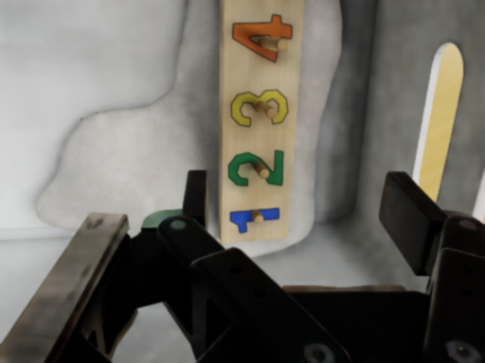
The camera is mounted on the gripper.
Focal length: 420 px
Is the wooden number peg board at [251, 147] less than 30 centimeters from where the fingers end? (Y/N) Y
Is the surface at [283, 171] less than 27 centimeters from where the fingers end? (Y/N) Y
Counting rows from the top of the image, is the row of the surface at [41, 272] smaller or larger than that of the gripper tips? larger
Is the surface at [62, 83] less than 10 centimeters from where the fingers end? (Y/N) N
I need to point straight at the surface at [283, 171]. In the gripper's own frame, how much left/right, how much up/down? right: 1.5 centimeters, down: 5.3 centimeters
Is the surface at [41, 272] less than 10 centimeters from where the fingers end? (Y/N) N
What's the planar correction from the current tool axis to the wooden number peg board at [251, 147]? left: 0.9 centimeters, down: 3.3 centimeters
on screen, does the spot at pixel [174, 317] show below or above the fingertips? below
